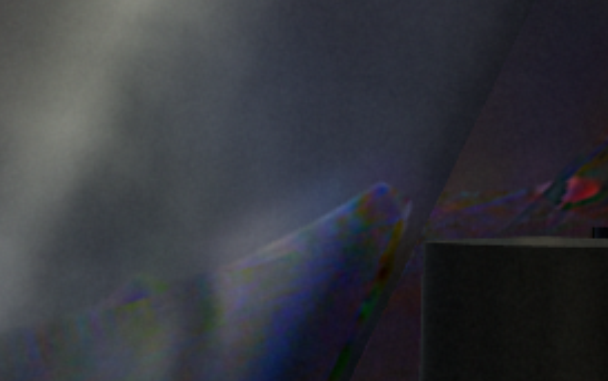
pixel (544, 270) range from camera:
5 cm.
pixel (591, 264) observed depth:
5 cm.
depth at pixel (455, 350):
5 cm.
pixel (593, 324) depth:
5 cm.
